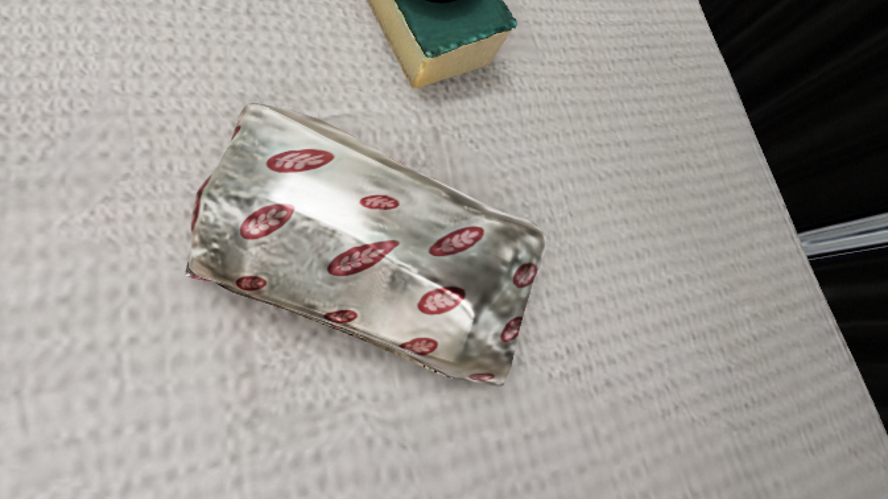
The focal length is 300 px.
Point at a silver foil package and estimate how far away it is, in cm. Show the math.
Location: (265, 221)
Endpoints: (206, 179), (526, 303)
Span in the image = sqrt((526 - 206)**2 + (303 - 179)**2) = 343 px
True span ~ 14.3 cm
Distance = focal length * true span / span in the image = 300 * 14.3 / 343 = 12.5 cm
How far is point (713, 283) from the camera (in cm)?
20.1
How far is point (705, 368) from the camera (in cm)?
18.6
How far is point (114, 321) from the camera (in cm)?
13.1
